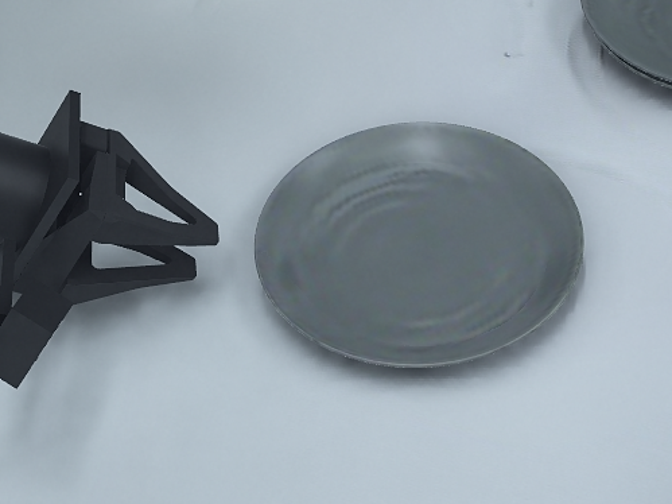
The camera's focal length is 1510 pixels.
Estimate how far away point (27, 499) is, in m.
0.735
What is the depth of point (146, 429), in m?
0.765
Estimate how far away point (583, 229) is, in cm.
86.4
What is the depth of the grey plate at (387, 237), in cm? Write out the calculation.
Real size ≈ 18.2 cm
Edge pixels: (254, 245), (584, 245)
Apparent size = 584 - 254 = 330 px
Distance from the camera = focal length × real size / apparent size = 1510 × 18.2 / 330 = 83.3 cm
